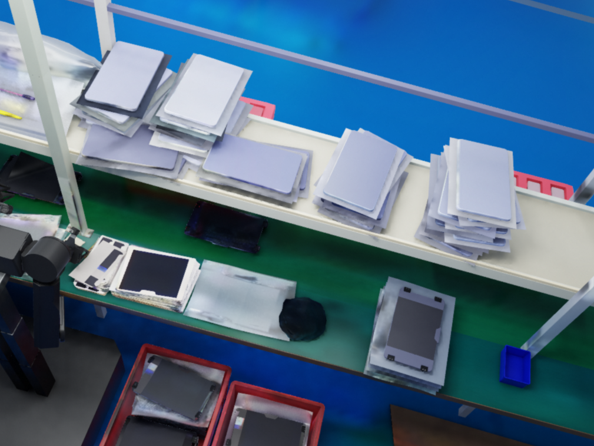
**Question:** What's the camera depth reading for the spot at pixel 286,290? Measure in m. Tell me briefly.
**Answer:** Roughly 2.67 metres.

**Question:** Work out how far the spot at pixel 286,290 is from the spot at pixel 128,129. Measure in m. Tell me briefly.
**Answer:** Close to 0.93 metres.

**Question:** Could you tell me how far apart the spot at pixel 96,262 and the spot at pixel 100,117 really are? Measure in m. Tell me briefly.
**Answer:** Around 0.63 metres, point to point.

